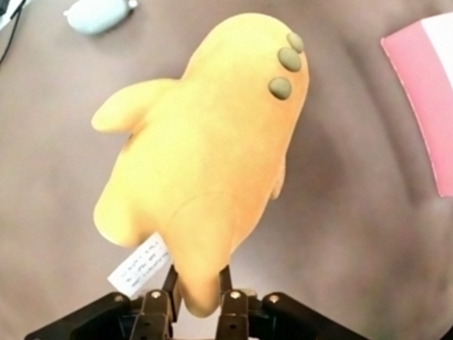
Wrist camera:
gripper tip distance to the small egg-shaped plush toy at <103, 6> (inches): 13.8
